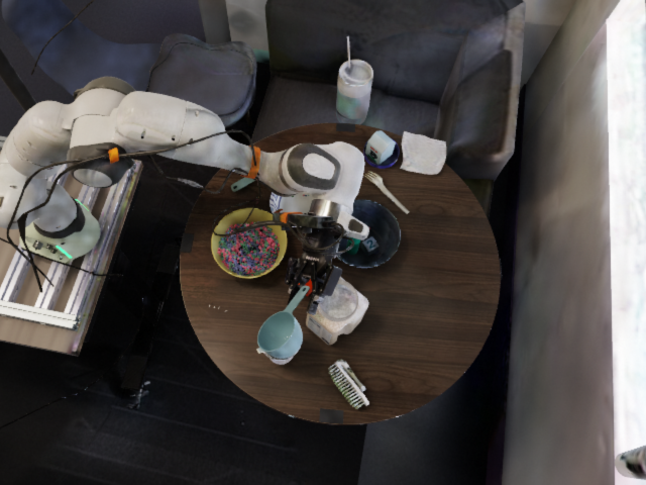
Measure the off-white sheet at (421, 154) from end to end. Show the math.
Real span: about 11.4 cm
Edges: (401, 149), (444, 160)
Span in the image = sqrt((444 - 401)^2 + (160 - 149)^2) = 44 px
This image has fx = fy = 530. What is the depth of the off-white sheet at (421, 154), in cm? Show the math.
Depth = focal length * real span / span in the image = 530 * 11.4 / 44 = 137.3 cm
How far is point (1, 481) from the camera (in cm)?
207.0
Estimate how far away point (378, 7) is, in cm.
203.3
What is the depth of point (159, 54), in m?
2.29
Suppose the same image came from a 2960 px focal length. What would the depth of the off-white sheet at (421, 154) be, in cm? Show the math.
Depth = focal length * real span / span in the image = 2960 * 11.4 / 44 = 766.9 cm
